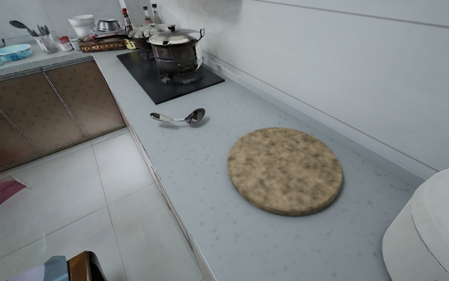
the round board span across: 319 millimeters
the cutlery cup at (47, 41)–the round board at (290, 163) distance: 2011 millimeters
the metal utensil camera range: 806 millimeters
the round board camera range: 614 millimeters
